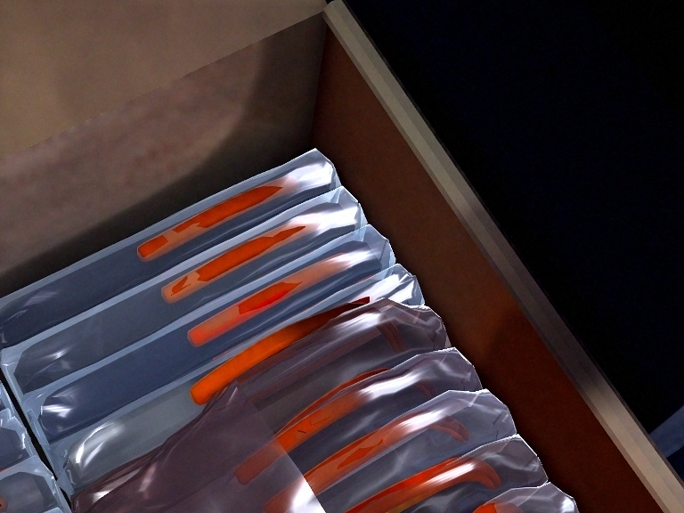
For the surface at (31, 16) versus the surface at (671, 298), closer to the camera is the surface at (671, 298).
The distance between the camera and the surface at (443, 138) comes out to 38.3 cm.
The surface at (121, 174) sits 38.9 cm from the camera.
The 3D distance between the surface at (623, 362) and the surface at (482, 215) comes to 6.7 cm.
